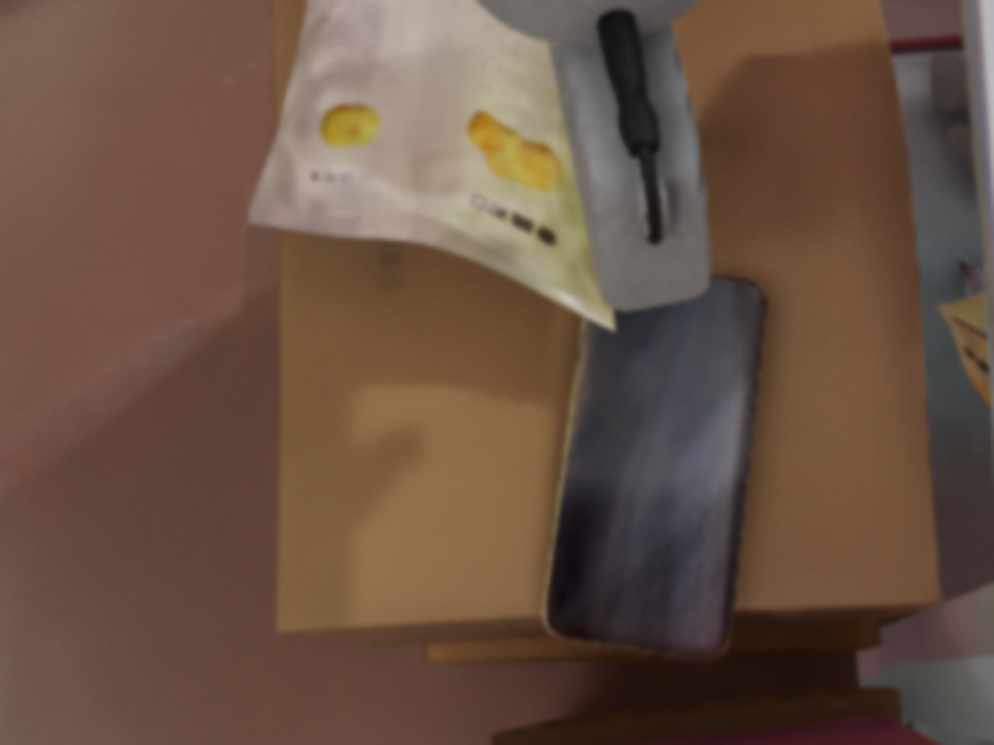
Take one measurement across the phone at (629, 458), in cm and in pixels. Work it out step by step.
Actual span ≈ 7.9 cm
Endpoints: (564, 451), (747, 473)
Apparent span = sqrt((747 - 564)^2 + (473 - 451)^2) = 184 px
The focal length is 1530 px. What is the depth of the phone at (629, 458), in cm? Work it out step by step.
Depth = focal length * actual span / apparent span = 1530 * 7.9 / 184 = 65.7 cm
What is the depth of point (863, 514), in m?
0.65
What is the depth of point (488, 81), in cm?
65.2
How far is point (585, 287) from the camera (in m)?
0.65
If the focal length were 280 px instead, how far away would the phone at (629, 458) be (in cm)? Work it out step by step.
Depth = focal length * actual span / apparent span = 280 * 7.9 / 184 = 12.0 cm
